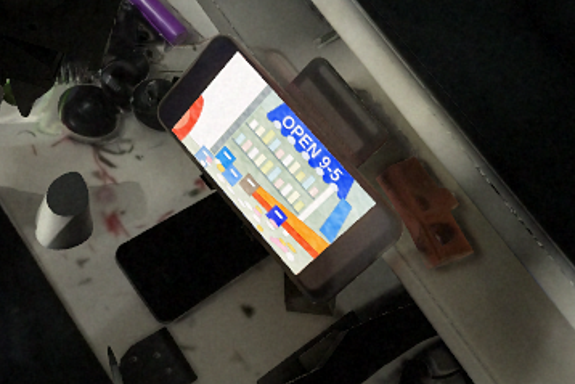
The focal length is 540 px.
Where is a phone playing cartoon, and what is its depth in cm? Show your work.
Pixel: (281, 196)
Endpoints: (184, 72), (365, 269)
Apparent size = √((365 − 184)² + (269 − 72)²) = 268 px
Real size ≈ 16.6 cm
Depth = focal length × real size ÷ apparent size = 540 × 16.6 ÷ 268 = 33.4 cm
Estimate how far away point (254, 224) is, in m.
0.337
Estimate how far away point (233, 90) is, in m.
0.330
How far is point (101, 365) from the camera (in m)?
0.345
